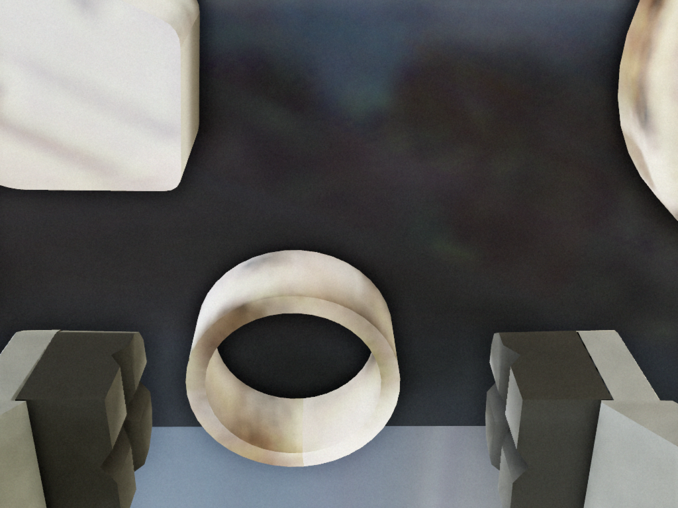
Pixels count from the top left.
[request] What's the straight distance from point (500, 254) over to the cream ring at (256, 283)? No need to be exact. Say it as you would aloud.
[reply] three centimetres
[request] How far off is the cream ring at (256, 283) from whoever took this picture? No need to be exact. Say it as you would aloud.
[reply] eleven centimetres
[request] Guess how far point (669, 63) is from the lens. No need to be exact. Say it as you would aloud.
[reply] nine centimetres
[request] Checking: how far is point (249, 64) from my camera right now? No need to be exact. Say it as you would aloud.
[reply] ten centimetres
[request] For this image, is the camera closer to point (544, 38) or not, when compared with point (312, 338)?
[reply] yes
[request] How far into the scene is point (333, 108), counting from the camera? No need to be exact. Say it as you would aloud.
[reply] ten centimetres
[request] Along the viewing direction, how far away is point (500, 254)? No need to be exact. Say it as you would aloud.
[reply] twelve centimetres
